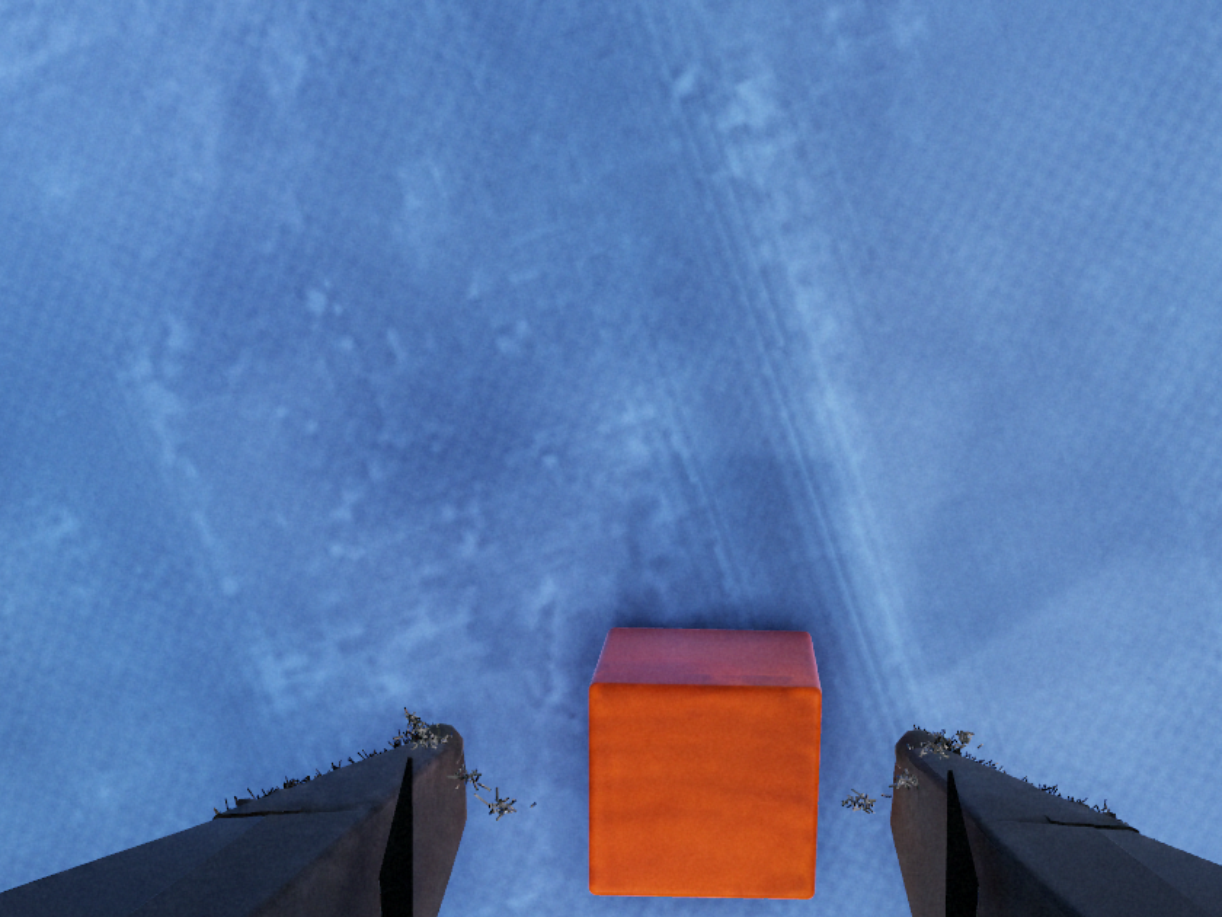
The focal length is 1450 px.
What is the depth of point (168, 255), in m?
0.171
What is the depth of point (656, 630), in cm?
17.8
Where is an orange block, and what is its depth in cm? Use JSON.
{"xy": [687, 713], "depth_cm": 15.6}
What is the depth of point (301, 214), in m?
0.170
